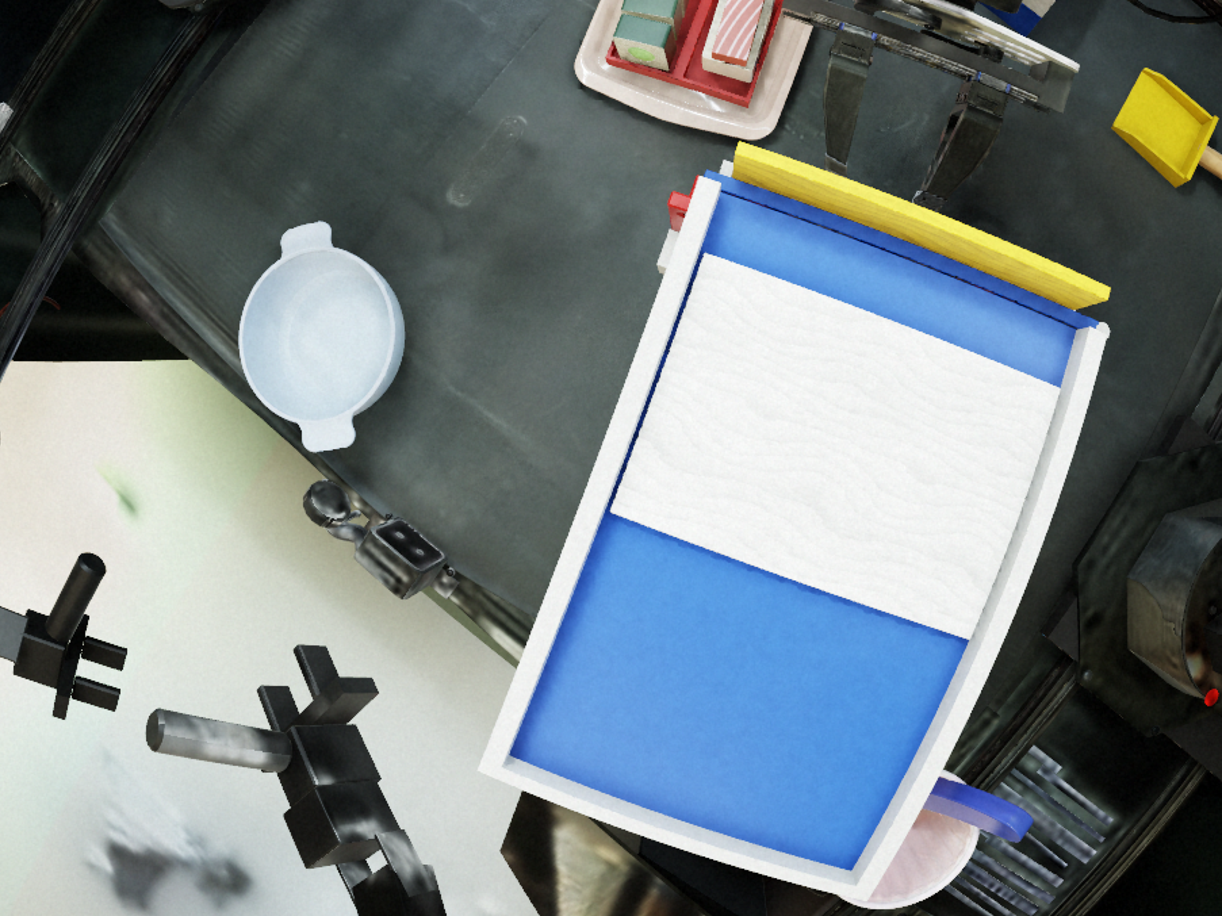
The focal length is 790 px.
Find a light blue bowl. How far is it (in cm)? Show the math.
Location: (291, 361)
Endpoints: (272, 410), (366, 263)
Size in the image = sqrt((366 - 272)^2 + (410 - 263)^2) = 174 px
Physical size: about 12.2 cm
Distance from the camera = focal length * physical size / size in the image = 790 * 12.2 / 174 = 55.4 cm
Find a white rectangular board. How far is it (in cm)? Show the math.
Location: (901, 525)
Endpoints: (790, 578), (886, 318)
Size in the image = sqrt((886 - 790)^2 + (578 - 318)^2) = 277 px
Physical size: about 10.0 cm
Distance from the camera = focal length * physical size / size in the image = 790 * 10.0 / 277 = 28.5 cm
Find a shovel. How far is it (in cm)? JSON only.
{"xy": [1169, 142], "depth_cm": 46.4}
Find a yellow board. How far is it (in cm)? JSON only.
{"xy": [754, 167], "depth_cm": 26.5}
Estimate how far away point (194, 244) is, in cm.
58.6
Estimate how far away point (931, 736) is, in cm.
25.4
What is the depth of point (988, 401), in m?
0.26
